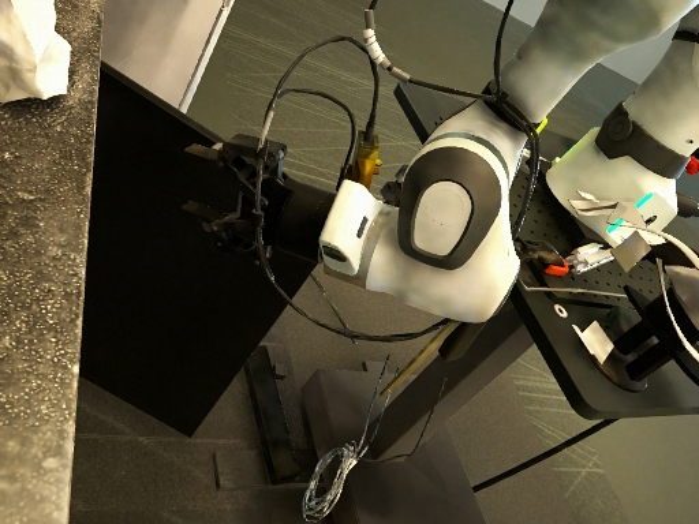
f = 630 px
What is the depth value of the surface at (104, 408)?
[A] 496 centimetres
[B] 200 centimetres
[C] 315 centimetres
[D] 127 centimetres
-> [D] 127 centimetres
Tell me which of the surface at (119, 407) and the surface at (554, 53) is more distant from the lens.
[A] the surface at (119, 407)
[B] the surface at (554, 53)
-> [A] the surface at (119, 407)
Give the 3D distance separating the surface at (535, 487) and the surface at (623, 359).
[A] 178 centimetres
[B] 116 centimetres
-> [B] 116 centimetres
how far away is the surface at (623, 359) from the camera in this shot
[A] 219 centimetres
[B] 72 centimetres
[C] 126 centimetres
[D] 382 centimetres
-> [B] 72 centimetres
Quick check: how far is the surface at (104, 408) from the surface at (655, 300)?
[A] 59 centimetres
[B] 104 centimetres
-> [B] 104 centimetres
